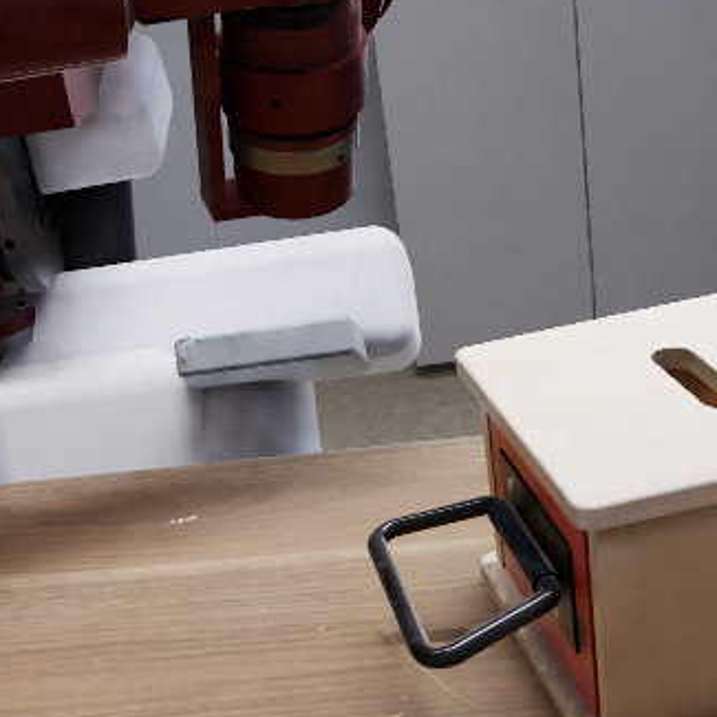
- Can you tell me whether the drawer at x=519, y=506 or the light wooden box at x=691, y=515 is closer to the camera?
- the light wooden box
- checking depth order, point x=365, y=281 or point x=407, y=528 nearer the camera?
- point x=407, y=528
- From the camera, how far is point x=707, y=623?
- 45.2 cm
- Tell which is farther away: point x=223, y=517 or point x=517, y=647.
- point x=223, y=517
